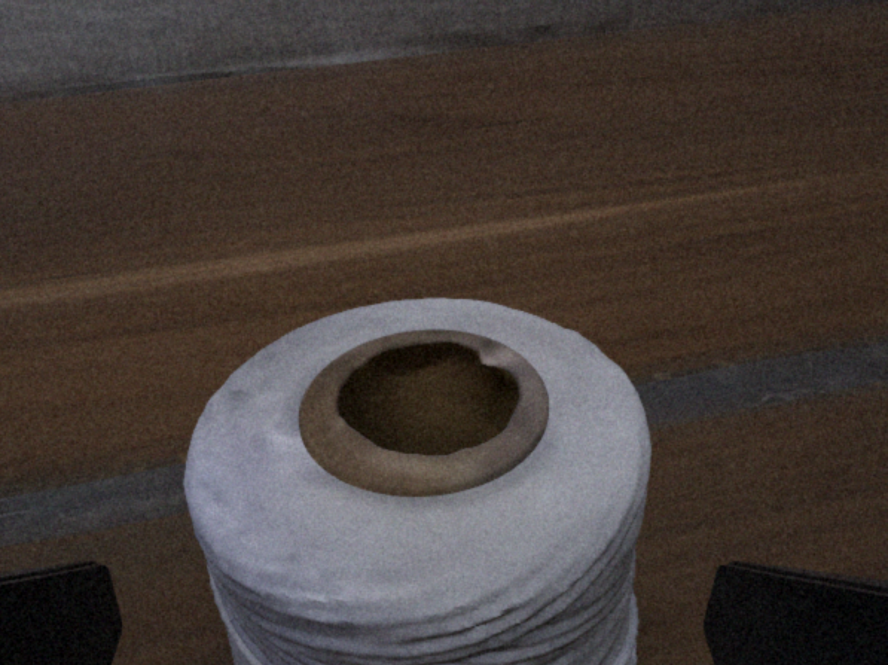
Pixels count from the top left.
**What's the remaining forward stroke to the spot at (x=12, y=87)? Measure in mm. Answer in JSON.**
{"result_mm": 344}

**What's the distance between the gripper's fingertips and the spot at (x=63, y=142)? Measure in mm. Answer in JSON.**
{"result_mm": 338}

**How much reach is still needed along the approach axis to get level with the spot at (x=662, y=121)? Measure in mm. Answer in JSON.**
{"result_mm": 294}

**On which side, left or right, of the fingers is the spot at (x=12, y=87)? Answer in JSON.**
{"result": "left"}

